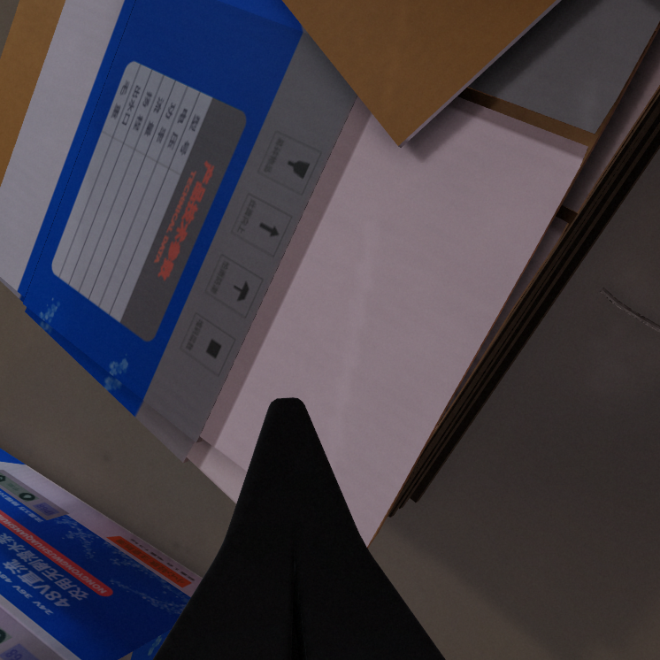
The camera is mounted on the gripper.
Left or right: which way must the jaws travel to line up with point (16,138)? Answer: Left
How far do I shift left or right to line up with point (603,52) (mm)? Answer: Right by 139 mm
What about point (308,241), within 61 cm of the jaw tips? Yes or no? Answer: Yes
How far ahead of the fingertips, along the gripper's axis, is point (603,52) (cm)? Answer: 22.4 cm
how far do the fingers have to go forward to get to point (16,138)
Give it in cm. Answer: 37.8 cm
